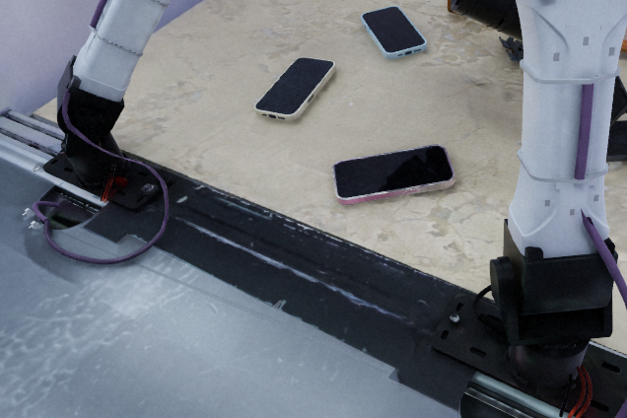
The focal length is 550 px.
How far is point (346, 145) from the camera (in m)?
0.763
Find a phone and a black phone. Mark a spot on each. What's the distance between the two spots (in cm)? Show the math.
Phone: at (295, 91), depth ~ 84.5 cm
Black phone: at (384, 183), depth ~ 68.6 cm
Difference across the image ~ 19.9 cm
Depth difference = 84.5 - 68.6 = 15.9 cm
Total distance = sqrt(difference across the image**2 + depth difference**2) = sqrt(19.9**2 + 15.9**2) = 25.5 cm
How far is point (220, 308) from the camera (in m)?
0.587
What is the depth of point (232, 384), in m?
0.524
